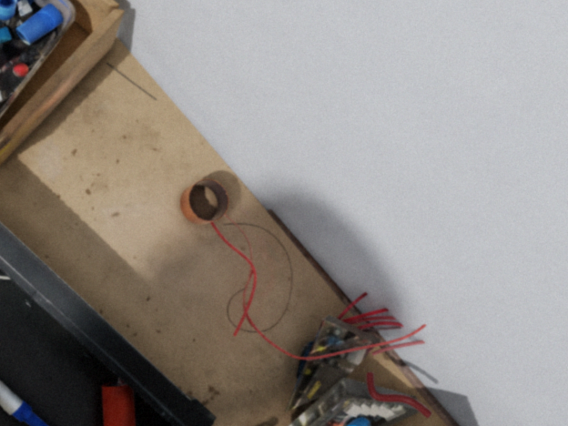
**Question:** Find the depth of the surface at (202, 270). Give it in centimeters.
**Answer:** 80.9 centimeters

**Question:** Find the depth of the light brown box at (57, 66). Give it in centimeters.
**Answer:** 75.2 centimeters

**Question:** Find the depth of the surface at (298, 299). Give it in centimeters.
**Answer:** 85.9 centimeters

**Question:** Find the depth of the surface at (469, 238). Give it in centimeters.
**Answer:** 58.8 centimeters

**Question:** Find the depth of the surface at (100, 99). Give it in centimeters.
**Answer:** 78.0 centimeters

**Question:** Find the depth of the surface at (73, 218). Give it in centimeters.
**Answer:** 75.0 centimeters

